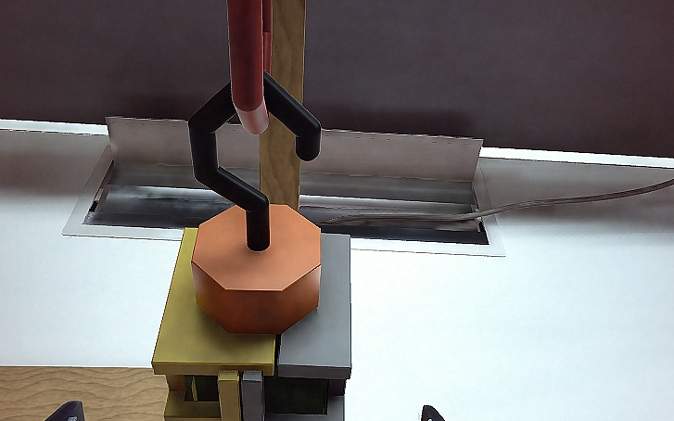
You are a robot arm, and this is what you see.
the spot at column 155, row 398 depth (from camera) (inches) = 14.9
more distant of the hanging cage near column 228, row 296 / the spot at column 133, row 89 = spot at column 133, row 89
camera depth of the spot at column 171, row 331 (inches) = 4.6
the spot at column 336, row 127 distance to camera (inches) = 24.6
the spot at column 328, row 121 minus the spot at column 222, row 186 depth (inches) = 20.2
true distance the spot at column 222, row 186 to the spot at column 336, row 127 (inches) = 20.6
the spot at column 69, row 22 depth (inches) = 21.6
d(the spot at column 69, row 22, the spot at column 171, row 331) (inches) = 20.4
